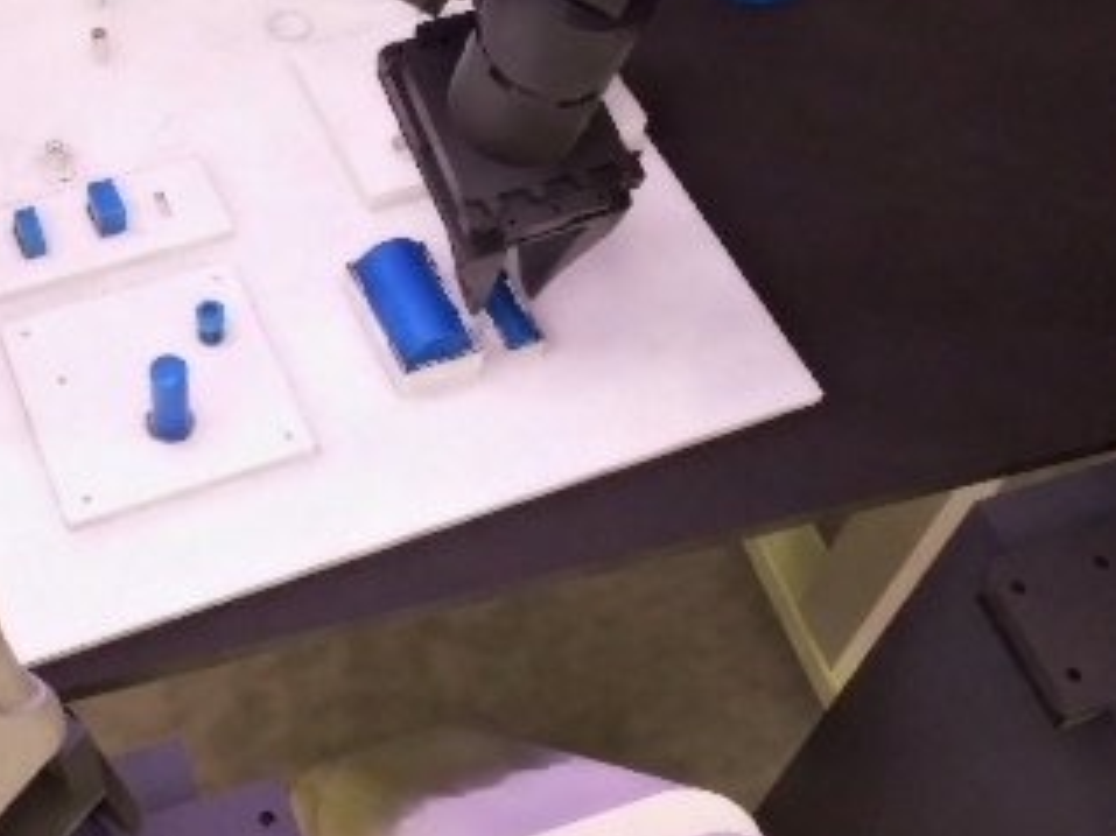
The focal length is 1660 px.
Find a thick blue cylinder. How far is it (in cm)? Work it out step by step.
Location: (432, 313)
Edges: (377, 245), (441, 359)
Size in the image = √((441 − 377)² + (359 − 245)²) = 131 px
True size ≈ 6.1 cm
Distance = focal length × true size ÷ size in the image = 1660 × 6.1 ÷ 131 = 77.3 cm
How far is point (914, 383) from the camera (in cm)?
76.2
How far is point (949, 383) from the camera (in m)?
0.763
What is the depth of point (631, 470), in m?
0.727
